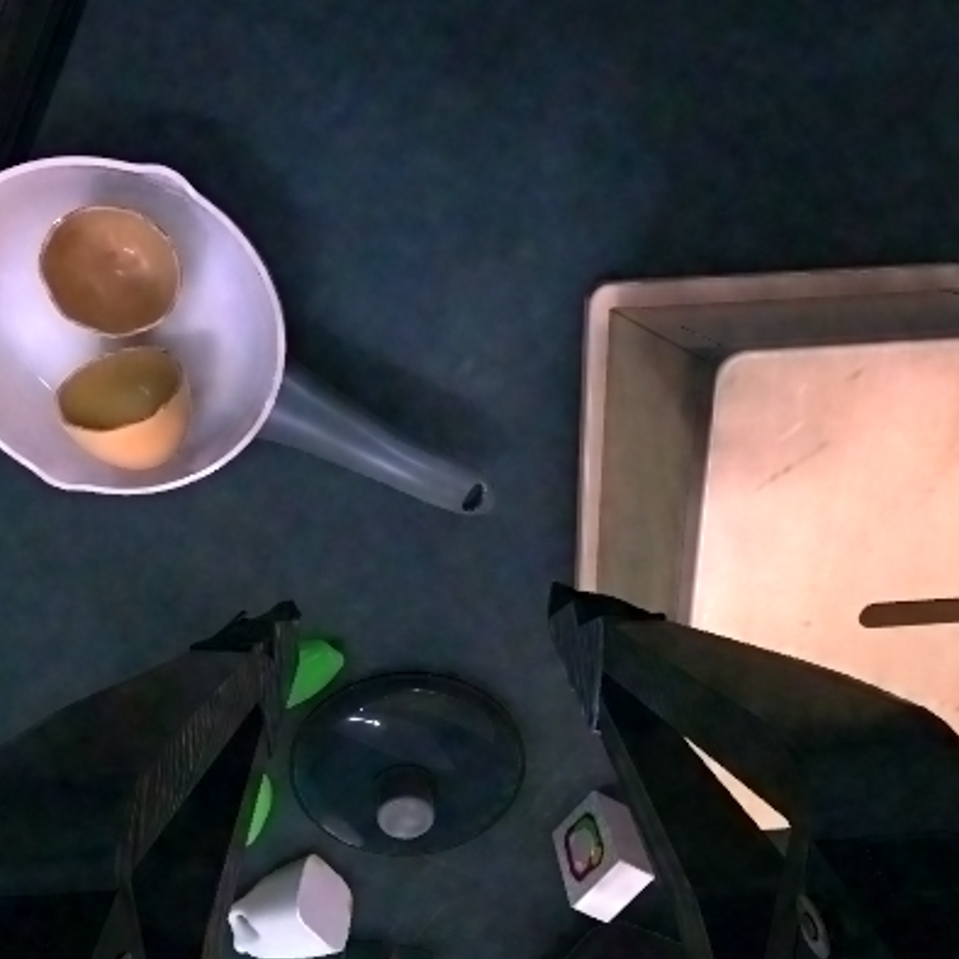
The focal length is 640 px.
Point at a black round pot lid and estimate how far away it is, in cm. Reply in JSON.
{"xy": [388, 780], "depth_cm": 30.1}
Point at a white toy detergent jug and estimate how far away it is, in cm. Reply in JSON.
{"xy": [305, 926], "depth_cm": 30.8}
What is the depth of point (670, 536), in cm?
19.2
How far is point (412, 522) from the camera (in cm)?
27.7
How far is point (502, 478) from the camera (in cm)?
27.1
